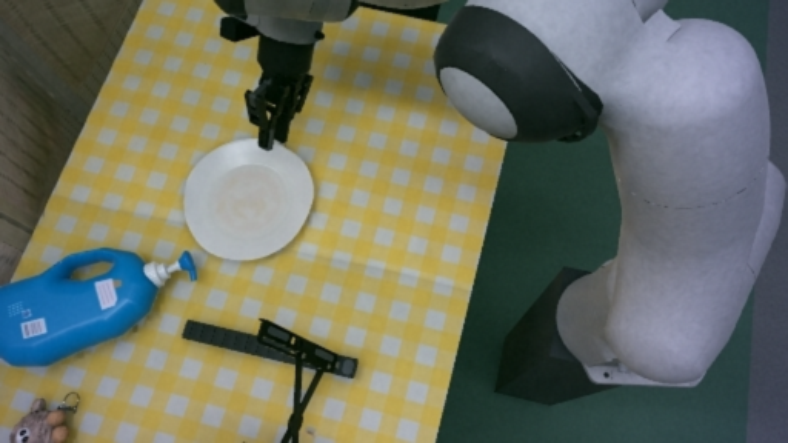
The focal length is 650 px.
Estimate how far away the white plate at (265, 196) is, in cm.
103.6
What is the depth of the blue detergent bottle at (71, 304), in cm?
98.6
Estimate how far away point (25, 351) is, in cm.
91.1
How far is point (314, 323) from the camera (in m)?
0.97
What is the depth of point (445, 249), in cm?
100.3
